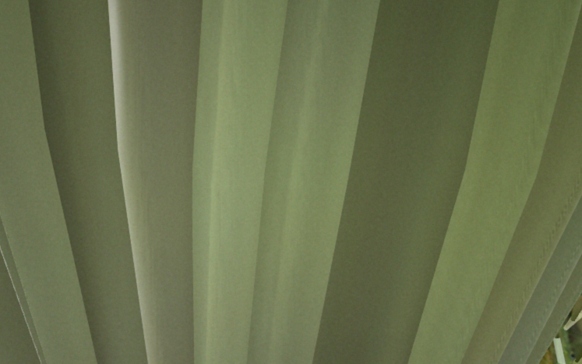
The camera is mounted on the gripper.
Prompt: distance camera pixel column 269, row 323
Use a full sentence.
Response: Seen from the camera, pixel column 269, row 323 lies at a depth of 27 mm.

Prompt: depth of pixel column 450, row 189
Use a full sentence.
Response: The picture puts pixel column 450, row 189 at a depth of 30 mm.

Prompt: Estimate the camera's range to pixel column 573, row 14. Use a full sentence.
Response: From the viewpoint of this photo, pixel column 573, row 14 is 23 mm away.

